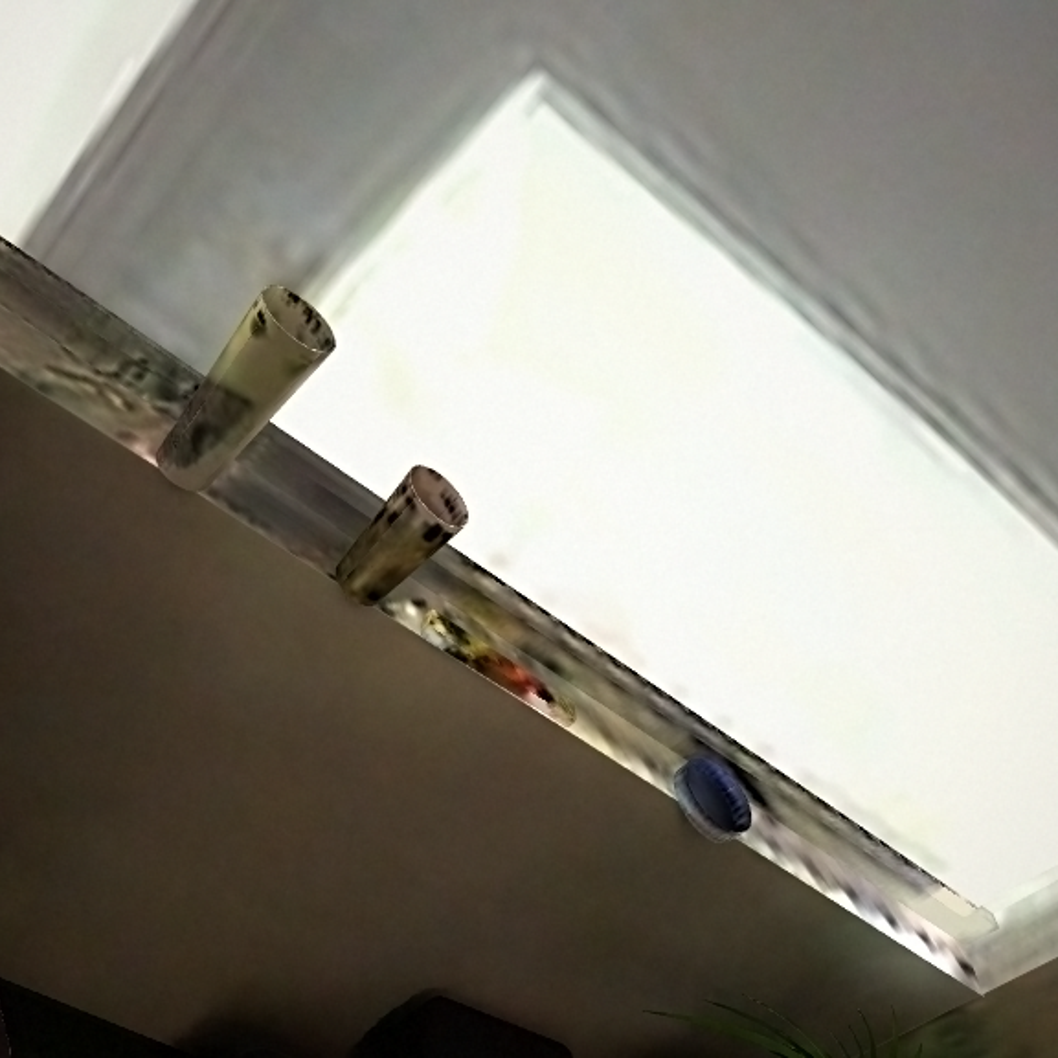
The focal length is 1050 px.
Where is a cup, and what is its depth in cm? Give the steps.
Location: (366, 566)
Endpoints: (357, 602), (449, 482)
Size in pixels = sqrt((449 - 357)^2 + (602 - 482)^2) = 151 px
Actual size ≈ 12.8 cm
Distance = focal length * actual size / size in pixels = 1050 * 12.8 / 151 = 89.0 cm
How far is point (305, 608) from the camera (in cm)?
91.0
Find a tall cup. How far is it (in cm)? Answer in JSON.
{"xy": [289, 342], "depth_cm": 74.4}
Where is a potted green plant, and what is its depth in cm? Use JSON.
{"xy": [787, 1053], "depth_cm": 98.9}
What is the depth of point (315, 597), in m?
0.903
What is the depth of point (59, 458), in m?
0.822
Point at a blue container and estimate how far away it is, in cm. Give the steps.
Location: (704, 809)
Endpoints: (685, 764), (738, 835)
Size in pixels = sqrt((738 - 685)^2 + (835 - 764)^2) = 89 px
Actual size ≈ 9.3 cm
Distance = focal length * actual size / size in pixels = 1050 * 9.3 / 89 = 109.7 cm
